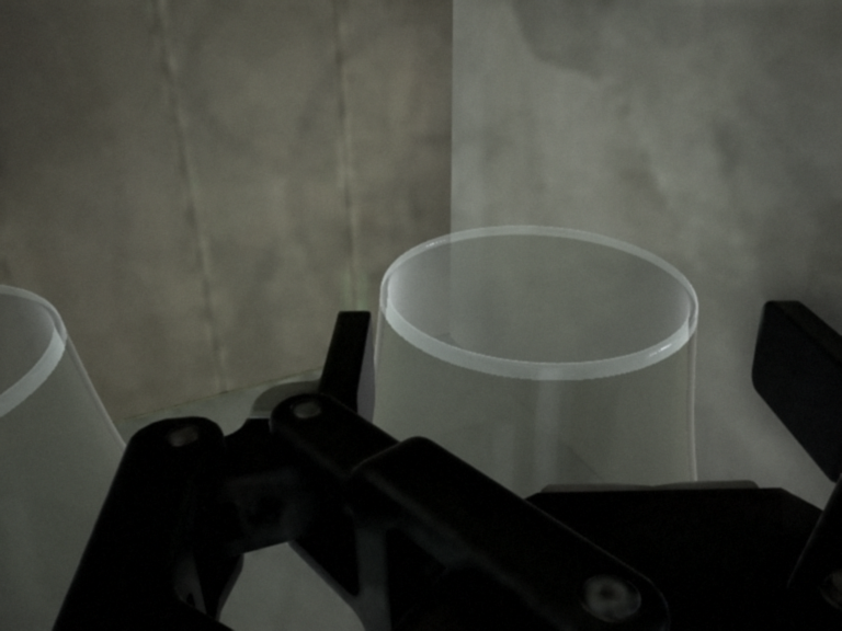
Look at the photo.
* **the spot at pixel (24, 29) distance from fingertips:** 19 cm
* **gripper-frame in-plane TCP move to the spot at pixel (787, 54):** right 5 cm, up 6 cm
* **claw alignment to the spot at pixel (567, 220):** right 2 cm, up 0 cm
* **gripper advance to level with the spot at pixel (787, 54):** 1 cm
